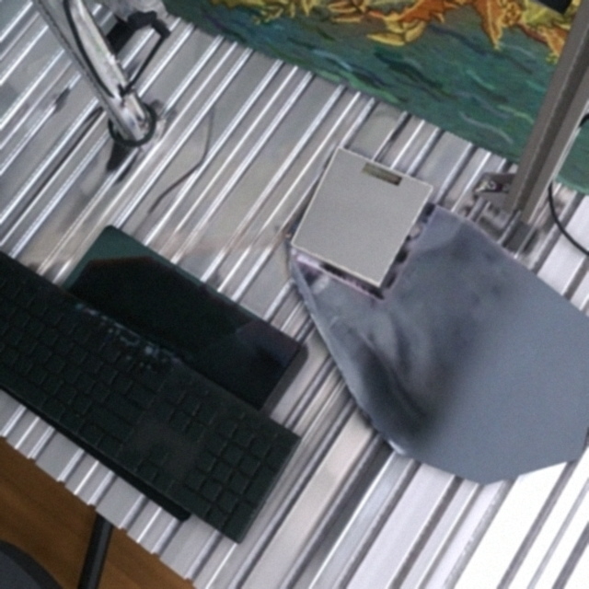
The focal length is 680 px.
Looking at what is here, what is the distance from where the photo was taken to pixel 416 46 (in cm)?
78.0

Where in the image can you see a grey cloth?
[476,317]

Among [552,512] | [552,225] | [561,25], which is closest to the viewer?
[552,512]

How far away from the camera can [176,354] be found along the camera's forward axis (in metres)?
0.70

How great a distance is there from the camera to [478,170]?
0.73 metres

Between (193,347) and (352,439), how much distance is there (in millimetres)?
186

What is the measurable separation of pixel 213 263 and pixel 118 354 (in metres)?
0.14

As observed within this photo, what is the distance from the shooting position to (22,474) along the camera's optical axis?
1.44 metres

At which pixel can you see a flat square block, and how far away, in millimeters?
[367, 196], 720 millimeters

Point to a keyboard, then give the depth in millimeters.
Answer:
(43, 340), 703 millimeters

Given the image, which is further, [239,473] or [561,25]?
[561,25]

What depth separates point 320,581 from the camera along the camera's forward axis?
63.5cm

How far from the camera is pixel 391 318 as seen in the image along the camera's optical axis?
2.259 ft

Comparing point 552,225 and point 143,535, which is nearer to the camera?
point 143,535

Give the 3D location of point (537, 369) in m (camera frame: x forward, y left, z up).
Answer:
(0.658, -0.235, -0.072)

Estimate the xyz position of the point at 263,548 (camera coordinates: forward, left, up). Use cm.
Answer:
(65.9, 3.0, -24.5)

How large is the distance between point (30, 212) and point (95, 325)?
0.17m

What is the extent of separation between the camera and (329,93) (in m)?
0.78

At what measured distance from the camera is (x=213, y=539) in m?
0.67

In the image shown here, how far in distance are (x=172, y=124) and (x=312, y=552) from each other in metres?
0.49
